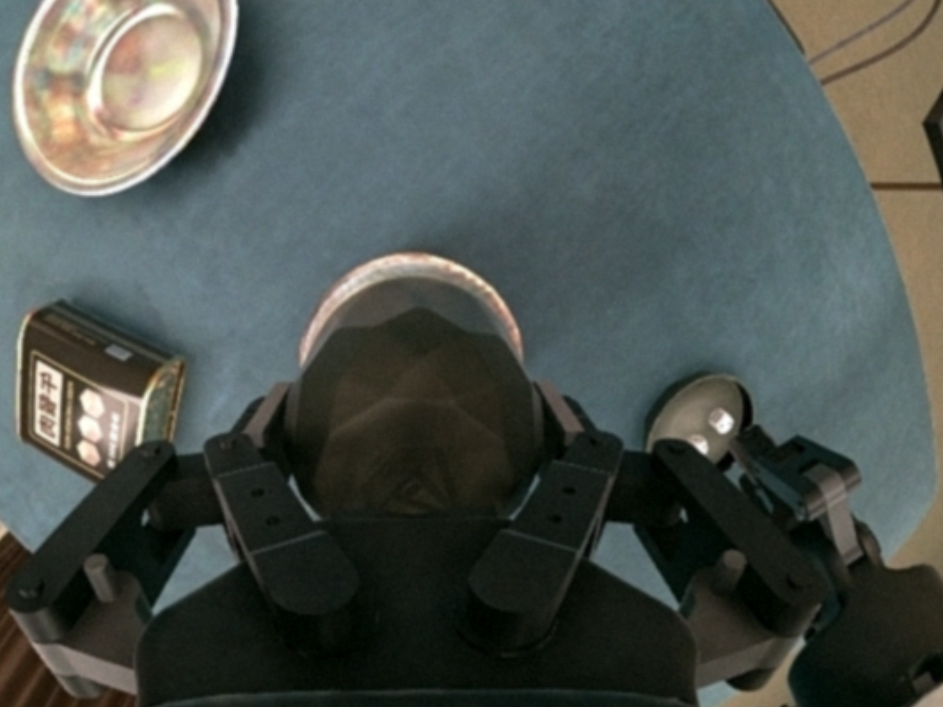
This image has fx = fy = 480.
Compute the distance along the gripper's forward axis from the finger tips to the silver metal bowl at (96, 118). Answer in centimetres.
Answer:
9.7
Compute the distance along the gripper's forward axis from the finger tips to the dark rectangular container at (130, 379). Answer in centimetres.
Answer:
5.7
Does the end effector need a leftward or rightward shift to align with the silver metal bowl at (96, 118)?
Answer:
left
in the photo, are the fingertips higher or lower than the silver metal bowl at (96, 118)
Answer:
lower
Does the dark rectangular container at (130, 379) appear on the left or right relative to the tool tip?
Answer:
left
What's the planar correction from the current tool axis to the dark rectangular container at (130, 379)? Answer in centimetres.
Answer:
14.1 left; 1.4 down
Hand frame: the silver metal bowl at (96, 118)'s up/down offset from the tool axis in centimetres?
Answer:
12.4 up
